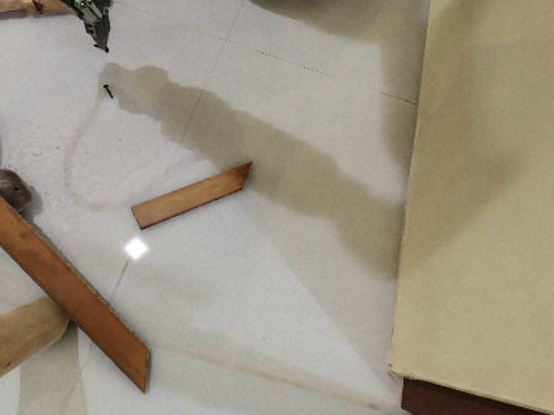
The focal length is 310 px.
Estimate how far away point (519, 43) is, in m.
0.368
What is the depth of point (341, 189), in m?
0.492
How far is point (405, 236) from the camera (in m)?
0.472
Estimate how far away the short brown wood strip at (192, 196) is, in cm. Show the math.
Real size ≈ 16.4 cm
Opposite edges: (136, 218), (247, 176)
Apparent size = √((247 − 136)² + (218 − 176)²) = 119 px
Distance from the camera = focal length × real size ÷ apparent size = 310 × 16.4 ÷ 119 = 42.7 cm
